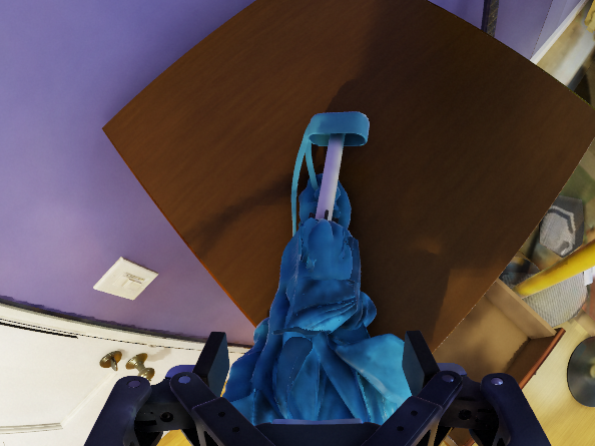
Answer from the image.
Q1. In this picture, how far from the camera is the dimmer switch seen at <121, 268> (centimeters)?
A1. I'd say 62.0 centimeters.

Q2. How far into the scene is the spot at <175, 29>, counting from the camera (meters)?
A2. Around 0.400 meters.

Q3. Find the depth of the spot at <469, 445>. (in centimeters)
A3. It's roughly 64.1 centimeters from the lens.

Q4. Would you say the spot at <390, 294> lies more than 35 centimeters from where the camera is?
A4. No

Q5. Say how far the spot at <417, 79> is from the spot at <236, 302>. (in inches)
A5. About 10.3 inches.

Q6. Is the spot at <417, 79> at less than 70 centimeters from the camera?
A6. Yes

